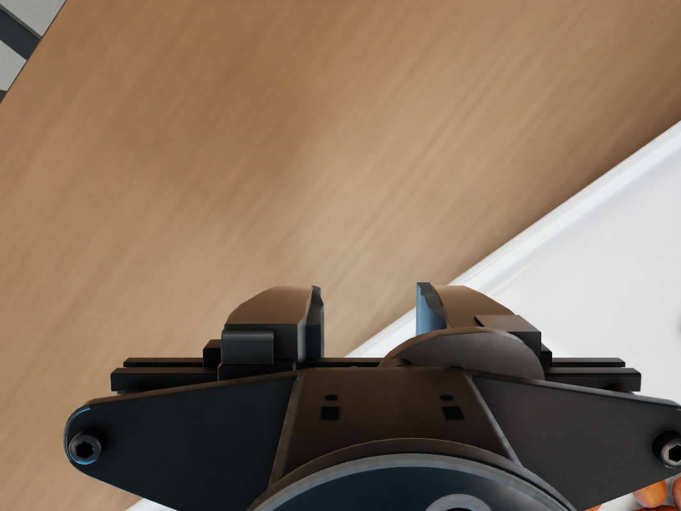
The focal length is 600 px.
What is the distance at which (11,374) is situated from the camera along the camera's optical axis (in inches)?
9.22

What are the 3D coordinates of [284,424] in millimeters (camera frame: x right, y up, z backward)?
(-7, -22, -78)

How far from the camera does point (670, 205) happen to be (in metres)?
0.220

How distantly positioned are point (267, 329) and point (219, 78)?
0.435 feet

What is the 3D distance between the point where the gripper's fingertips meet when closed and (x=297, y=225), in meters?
0.078

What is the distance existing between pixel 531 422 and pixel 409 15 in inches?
6.32

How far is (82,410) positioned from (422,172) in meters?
0.154

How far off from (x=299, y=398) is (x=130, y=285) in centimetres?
16.3

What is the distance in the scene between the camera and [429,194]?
8.73 inches

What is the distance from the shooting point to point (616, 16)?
211 millimetres

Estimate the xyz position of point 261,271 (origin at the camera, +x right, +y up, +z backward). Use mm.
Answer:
(-30, -6, -227)

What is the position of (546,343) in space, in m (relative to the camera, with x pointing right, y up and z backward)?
(0.079, -0.034, -0.229)

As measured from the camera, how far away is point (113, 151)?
0.720 ft

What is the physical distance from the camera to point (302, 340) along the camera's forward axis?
0.118 m

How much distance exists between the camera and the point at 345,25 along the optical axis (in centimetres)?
21.2

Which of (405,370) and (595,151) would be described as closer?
(405,370)

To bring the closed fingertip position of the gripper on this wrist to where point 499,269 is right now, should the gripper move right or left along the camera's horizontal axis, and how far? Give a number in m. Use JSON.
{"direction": "right", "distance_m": 0.048}

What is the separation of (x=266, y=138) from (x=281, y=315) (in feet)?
0.377

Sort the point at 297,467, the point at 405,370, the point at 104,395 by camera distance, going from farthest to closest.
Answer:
the point at 104,395
the point at 405,370
the point at 297,467

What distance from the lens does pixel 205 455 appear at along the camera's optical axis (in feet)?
0.316

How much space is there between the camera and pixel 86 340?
232 mm

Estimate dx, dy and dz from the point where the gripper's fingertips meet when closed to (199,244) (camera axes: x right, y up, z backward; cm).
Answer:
(-6.0, 2.3, -6.9)

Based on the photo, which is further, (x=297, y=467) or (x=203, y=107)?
(x=203, y=107)

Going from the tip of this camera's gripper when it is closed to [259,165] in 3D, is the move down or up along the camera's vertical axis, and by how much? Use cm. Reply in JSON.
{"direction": "up", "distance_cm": 5.2}

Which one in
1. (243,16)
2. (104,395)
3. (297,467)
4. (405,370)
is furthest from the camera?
(104,395)

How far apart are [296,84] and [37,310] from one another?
130 millimetres

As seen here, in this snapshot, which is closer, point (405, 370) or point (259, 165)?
point (405, 370)
